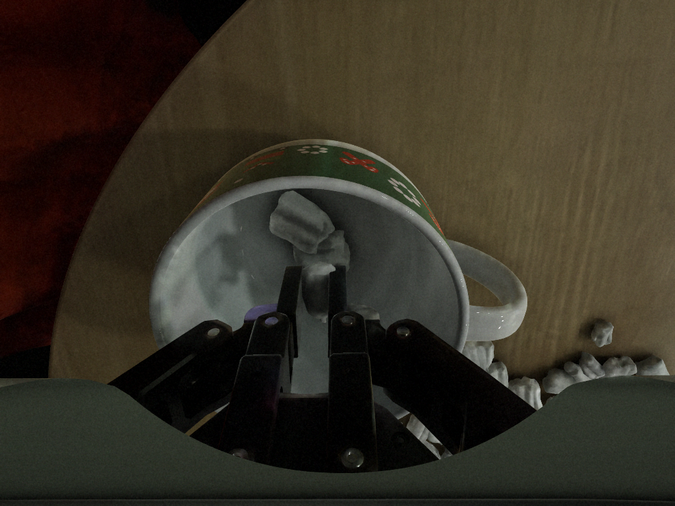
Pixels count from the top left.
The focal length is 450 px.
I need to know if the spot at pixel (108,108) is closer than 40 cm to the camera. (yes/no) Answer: Yes.
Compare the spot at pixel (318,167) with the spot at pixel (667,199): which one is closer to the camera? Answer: It's the spot at pixel (318,167).
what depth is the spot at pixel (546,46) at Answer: I'd say 20.4 cm.
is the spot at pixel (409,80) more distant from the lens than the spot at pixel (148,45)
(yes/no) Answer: No.
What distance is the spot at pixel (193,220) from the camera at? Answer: The depth is 14.8 cm.
